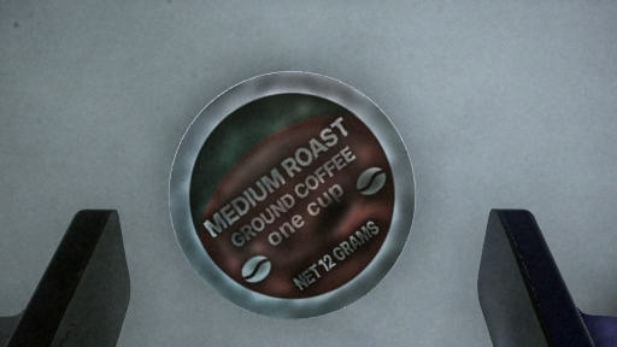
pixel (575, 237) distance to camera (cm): 18.4
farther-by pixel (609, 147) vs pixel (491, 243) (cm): 5.6
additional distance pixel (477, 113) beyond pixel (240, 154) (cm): 4.5
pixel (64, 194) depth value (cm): 18.3
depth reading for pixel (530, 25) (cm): 17.9
